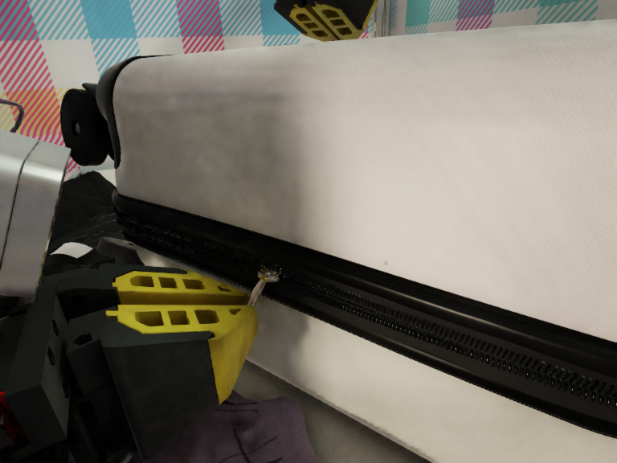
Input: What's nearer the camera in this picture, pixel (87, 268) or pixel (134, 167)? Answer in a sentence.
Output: I'd say pixel (87, 268).
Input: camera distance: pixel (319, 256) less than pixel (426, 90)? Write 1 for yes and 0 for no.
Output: 0
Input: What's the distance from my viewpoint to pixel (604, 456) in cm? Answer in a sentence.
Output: I'd say 12.5 cm.
